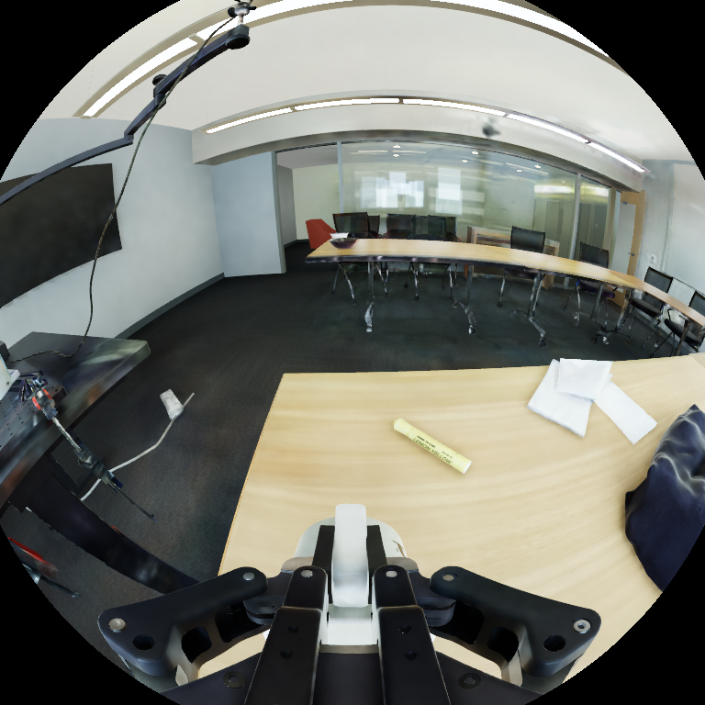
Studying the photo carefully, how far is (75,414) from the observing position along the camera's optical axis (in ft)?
0.689

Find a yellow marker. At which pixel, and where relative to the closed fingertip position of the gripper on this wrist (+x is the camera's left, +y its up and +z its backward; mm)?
(414, 436), offset (-83, -17, -228)

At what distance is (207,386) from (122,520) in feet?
3.506

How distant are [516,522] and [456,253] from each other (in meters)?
1.598

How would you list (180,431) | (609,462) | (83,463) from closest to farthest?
(83,463) < (609,462) < (180,431)

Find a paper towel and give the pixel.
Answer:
(589, 386)

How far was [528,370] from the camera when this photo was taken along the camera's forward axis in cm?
47.5

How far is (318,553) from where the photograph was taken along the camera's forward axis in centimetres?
8.5

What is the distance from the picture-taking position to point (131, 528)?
736 mm

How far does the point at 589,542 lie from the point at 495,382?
32.7 cm

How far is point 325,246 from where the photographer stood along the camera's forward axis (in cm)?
181.7

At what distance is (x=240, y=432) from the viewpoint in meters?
1.317

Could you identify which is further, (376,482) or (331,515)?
(376,482)

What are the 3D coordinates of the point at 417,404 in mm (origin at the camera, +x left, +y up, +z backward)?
(-102, -82, -415)

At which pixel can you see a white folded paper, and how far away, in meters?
(610, 400), 0.355 meters

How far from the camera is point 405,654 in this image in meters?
0.031

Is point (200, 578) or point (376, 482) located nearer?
point (376, 482)

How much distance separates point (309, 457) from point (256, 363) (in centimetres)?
171.7

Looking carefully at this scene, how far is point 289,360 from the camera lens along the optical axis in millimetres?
1938

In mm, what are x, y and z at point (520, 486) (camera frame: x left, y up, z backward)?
(-211, -167, -264)
